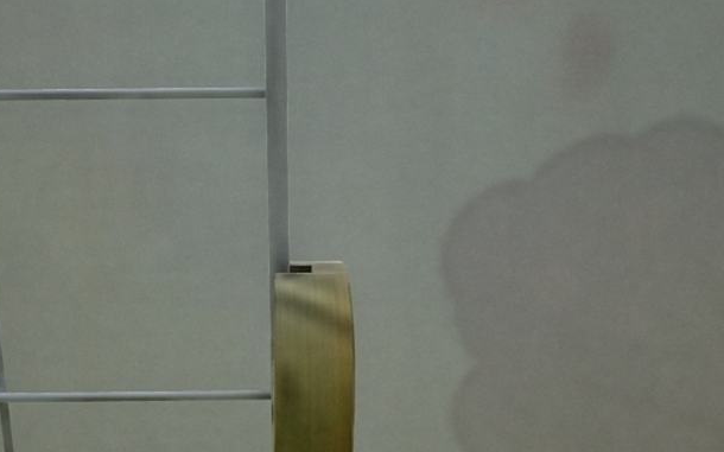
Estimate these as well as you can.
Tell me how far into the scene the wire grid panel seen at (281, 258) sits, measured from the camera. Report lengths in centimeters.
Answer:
13.3 centimeters.
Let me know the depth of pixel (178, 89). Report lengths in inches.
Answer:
5.0 inches.
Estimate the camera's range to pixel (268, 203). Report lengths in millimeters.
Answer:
131 millimeters.
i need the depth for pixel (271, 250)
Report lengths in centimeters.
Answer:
13.3 centimeters.
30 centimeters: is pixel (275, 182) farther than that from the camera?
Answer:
No.
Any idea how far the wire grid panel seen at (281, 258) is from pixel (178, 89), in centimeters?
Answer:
3.1 centimeters.
